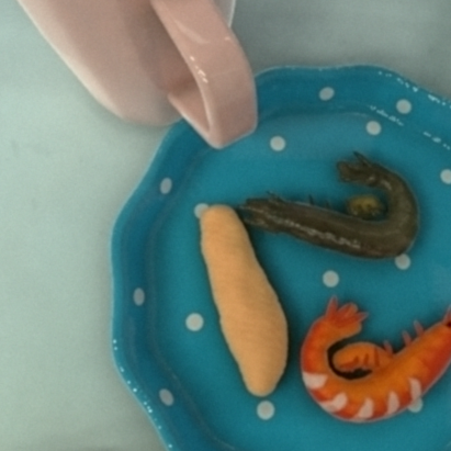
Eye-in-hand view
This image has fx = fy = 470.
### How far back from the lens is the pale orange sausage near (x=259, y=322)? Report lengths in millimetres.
190 mm

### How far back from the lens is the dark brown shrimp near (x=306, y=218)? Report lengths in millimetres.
202 mm

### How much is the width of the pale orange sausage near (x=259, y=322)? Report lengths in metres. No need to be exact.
0.02 m

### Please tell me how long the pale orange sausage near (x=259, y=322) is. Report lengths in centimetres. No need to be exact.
8 cm

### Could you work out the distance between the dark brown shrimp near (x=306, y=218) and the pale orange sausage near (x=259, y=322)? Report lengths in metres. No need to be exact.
0.05 m

